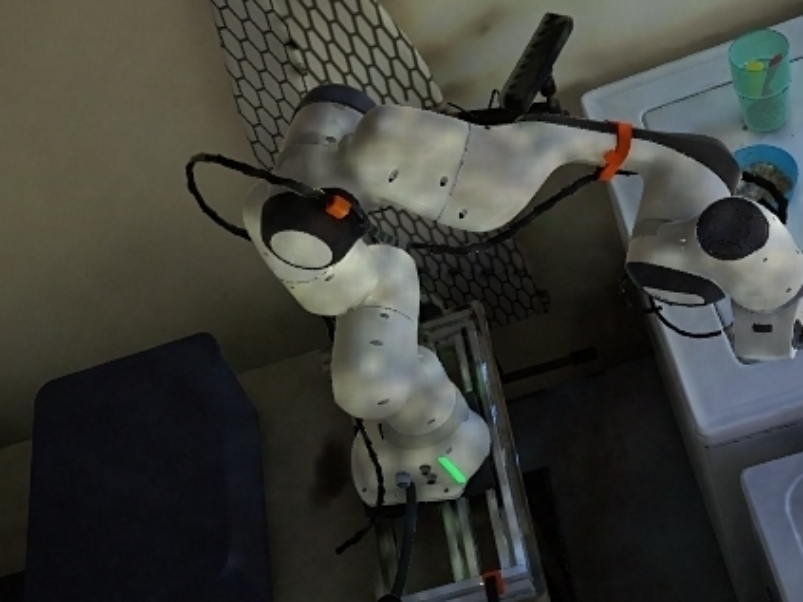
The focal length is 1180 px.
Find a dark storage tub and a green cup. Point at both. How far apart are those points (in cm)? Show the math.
Dark storage tub: pixel (154, 538), depth: about 172.5 cm
Green cup: pixel (764, 94), depth: about 172.0 cm
Offset in the image plane: about 110.4 cm
Depth offset = 172.5 - 172.0 = 0.5 cm
Distance = sqrt(offset in the image plane^2 + depth offset^2) = sqrt(110.4^2 + 0.5^2) = 110.4 cm
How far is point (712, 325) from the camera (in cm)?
165.8
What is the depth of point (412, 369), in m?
1.54
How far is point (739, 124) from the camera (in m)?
1.82
